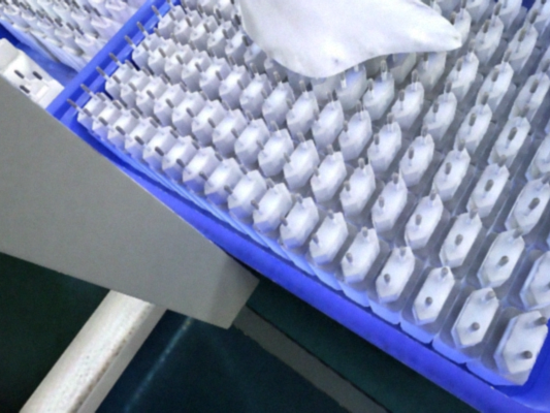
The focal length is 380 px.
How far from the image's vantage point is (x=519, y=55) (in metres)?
0.259

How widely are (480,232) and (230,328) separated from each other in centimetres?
20.8

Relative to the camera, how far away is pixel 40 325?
38.2 cm

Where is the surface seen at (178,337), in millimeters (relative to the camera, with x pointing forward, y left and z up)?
(331, 83, -113)

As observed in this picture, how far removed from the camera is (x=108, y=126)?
1.106 ft

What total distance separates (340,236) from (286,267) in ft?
0.134

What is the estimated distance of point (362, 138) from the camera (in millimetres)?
277

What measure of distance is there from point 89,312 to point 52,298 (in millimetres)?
50

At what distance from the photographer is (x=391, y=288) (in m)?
0.220

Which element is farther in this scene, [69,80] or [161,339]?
[69,80]

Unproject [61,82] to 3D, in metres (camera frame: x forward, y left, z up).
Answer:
(0.527, 0.288, 0.168)

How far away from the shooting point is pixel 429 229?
22.8 cm

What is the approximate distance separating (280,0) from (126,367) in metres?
0.327

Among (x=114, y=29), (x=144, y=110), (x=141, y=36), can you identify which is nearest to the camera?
(x=144, y=110)

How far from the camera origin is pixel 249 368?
11.92 inches

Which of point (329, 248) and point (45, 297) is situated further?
point (45, 297)

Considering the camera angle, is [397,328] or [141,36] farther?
[141,36]

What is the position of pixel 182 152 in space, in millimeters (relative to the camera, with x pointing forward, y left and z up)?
(312, 75, 44)

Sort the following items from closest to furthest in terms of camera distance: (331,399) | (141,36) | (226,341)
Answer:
(331,399), (226,341), (141,36)

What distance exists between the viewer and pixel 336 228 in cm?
24.6

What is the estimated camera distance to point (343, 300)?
22.5 cm

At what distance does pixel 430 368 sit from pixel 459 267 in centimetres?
6.7

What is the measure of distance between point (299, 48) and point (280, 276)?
0.554ft
